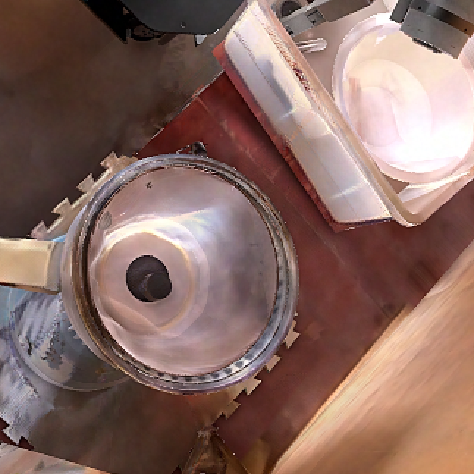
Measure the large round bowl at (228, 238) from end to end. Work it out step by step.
True span ≈ 28.6 cm
Edges: (182, 166), (182, 377)
Span in pixels = 377 − 166 = 211 px
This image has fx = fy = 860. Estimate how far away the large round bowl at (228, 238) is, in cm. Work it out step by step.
Distance from the camera = focal length × true span ÷ span in pixels = 860 × 28.6 ÷ 211 = 116.6 cm
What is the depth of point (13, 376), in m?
1.592
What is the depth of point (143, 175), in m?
1.128
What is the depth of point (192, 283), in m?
1.299
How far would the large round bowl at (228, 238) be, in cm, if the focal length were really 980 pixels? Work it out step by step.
Distance from the camera = focal length × true span ÷ span in pixels = 980 × 28.6 ÷ 211 = 132.8 cm
